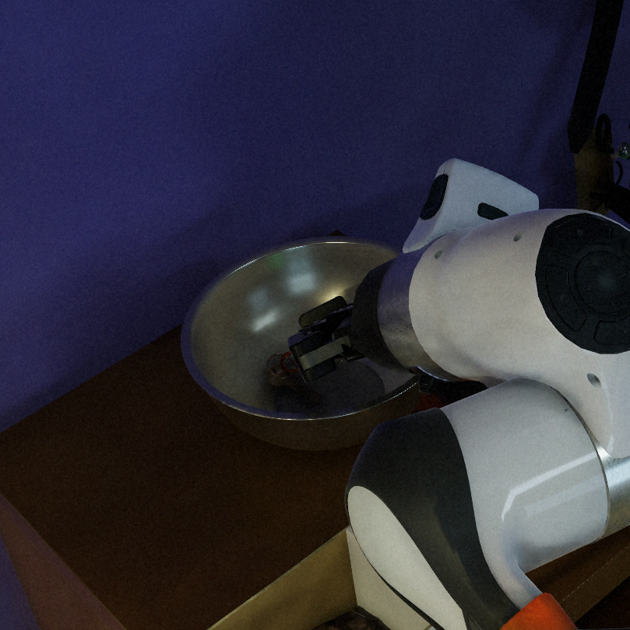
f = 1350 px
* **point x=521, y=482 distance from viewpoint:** 26.1 inches
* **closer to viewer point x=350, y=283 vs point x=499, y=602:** Point x=499, y=602
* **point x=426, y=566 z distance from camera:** 25.8 inches
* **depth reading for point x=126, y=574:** 35.7 inches
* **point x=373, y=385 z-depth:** 39.9 inches
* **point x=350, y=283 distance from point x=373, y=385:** 3.4 inches
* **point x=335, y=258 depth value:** 41.0 inches
